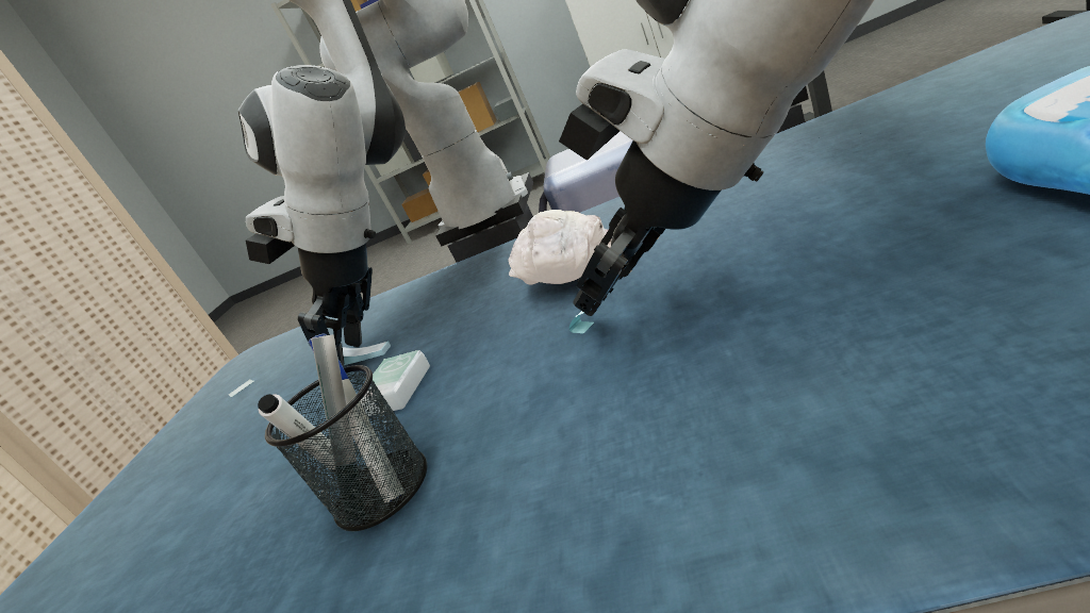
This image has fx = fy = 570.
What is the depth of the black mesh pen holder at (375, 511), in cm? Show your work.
Real span ≈ 12.6 cm
Opposite edges: (304, 388), (400, 508)
Span in pixels = √((400 − 304)² + (508 − 388)²) = 154 px
Distance = focal length × real span / span in pixels = 570 × 12.6 / 154 = 46.6 cm
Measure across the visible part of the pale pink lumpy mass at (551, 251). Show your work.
Real span ≈ 10.0 cm
Opposite edges: (533, 284), (575, 211)
Span in pixels = √((575 − 533)² + (284 − 211)²) = 84 px
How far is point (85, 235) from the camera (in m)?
1.197
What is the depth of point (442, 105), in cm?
96.9
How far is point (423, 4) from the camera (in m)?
0.900
